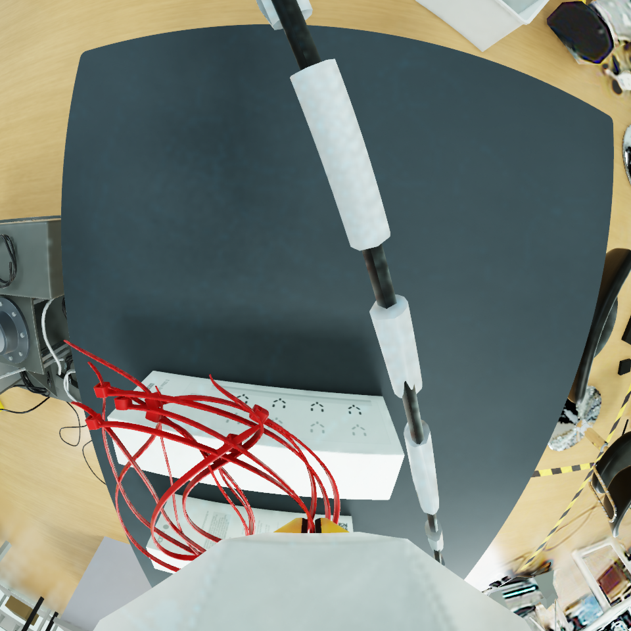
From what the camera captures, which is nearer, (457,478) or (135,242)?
(135,242)

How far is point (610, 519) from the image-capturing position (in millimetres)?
745

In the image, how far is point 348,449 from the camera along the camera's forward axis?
0.278 m

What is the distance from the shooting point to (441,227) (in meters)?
0.327

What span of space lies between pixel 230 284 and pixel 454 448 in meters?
0.358

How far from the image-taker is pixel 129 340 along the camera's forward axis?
0.362m

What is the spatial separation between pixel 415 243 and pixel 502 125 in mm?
177

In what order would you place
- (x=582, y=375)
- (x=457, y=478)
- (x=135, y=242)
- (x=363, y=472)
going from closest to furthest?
(x=363, y=472)
(x=135, y=242)
(x=457, y=478)
(x=582, y=375)

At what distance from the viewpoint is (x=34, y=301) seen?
78.5cm

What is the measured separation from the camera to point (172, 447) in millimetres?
273

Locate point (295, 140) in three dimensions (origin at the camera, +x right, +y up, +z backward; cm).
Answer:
(-1.9, 17.3, -30.3)

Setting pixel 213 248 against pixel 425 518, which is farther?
pixel 425 518

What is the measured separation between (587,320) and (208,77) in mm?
555

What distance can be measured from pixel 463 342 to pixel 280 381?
0.710ft

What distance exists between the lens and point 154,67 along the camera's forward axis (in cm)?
27.2

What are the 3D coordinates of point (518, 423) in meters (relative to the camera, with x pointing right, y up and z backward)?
(0.290, -0.152, -0.400)

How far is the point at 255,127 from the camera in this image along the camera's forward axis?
0.298 metres

